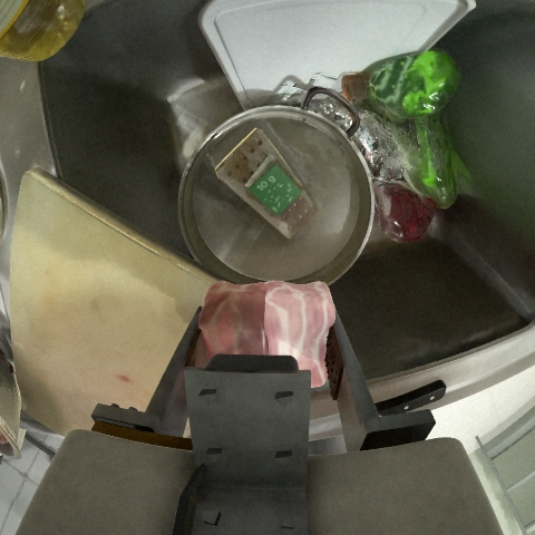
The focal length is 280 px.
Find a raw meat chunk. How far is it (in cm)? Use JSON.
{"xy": [220, 324], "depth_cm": 14.0}
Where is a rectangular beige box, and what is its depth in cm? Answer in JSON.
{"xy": [290, 222], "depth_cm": 37.4}
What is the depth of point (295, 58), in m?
0.271
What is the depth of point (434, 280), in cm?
39.6
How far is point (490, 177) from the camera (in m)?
0.310
